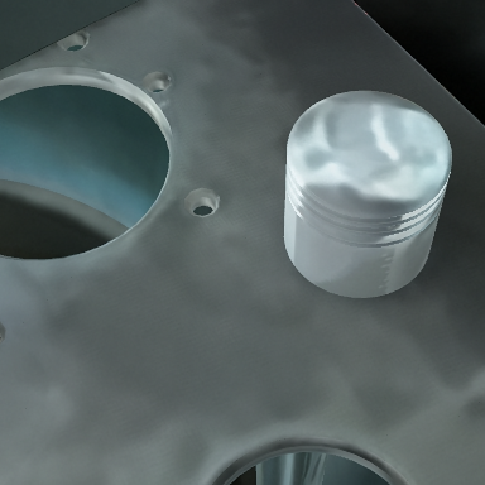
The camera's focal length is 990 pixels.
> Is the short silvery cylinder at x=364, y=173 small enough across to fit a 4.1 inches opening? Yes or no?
yes
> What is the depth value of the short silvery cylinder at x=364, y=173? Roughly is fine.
~10 inches
